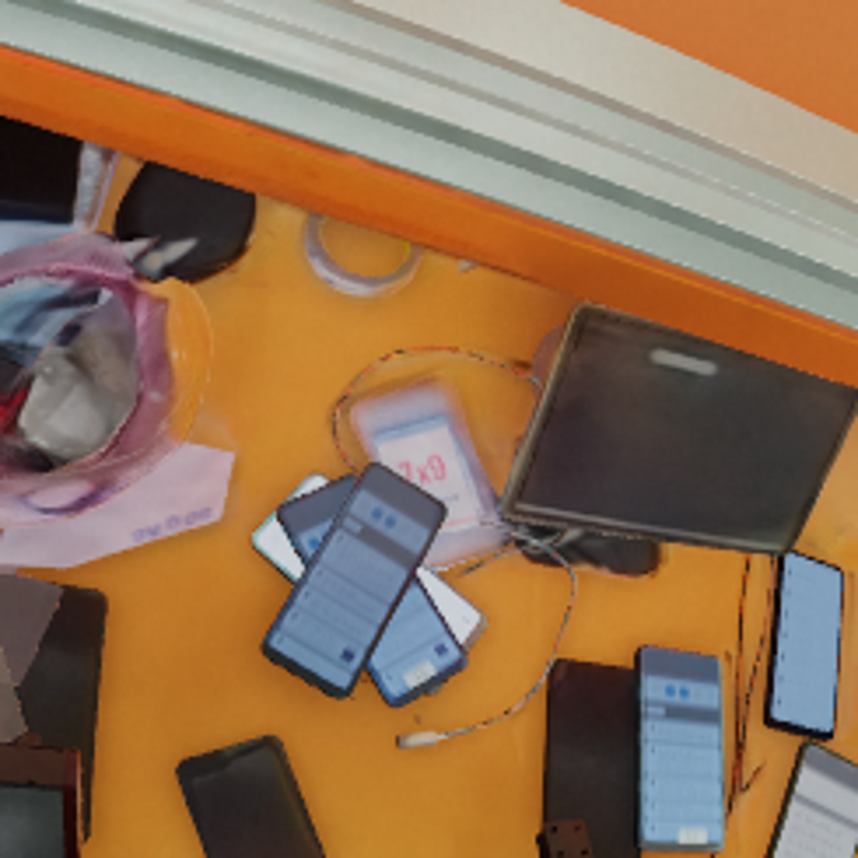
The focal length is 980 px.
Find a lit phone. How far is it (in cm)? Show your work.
Location: (362, 586)
Edges: (312, 555), (398, 605)
Span in the image = √((398 - 312)² + (605 - 555)²) = 99 px
True span ≈ 6.8 cm
Distance = focal length · true span / span in the image = 980 · 6.8 / 99 = 67.3 cm
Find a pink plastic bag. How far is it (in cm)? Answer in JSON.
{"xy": [131, 355], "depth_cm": 59.7}
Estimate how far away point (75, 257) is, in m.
0.602
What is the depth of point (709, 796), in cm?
69.3
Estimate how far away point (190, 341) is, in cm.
57.6
